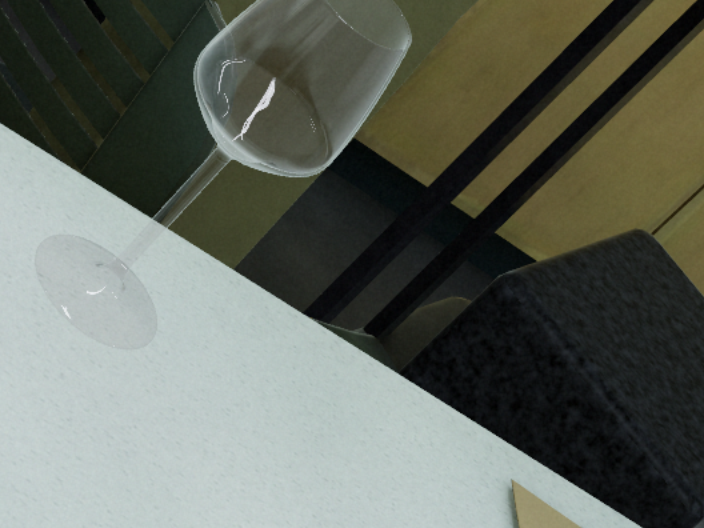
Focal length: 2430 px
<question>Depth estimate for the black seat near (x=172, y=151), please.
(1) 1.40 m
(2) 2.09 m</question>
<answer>(1)</answer>
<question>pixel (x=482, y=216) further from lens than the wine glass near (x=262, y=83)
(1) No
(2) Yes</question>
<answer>(2)</answer>
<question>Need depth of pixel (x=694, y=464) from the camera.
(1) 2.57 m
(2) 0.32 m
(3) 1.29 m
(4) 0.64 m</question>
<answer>(1)</answer>
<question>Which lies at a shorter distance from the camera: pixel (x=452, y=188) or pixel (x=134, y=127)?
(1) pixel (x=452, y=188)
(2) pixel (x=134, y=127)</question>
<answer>(2)</answer>
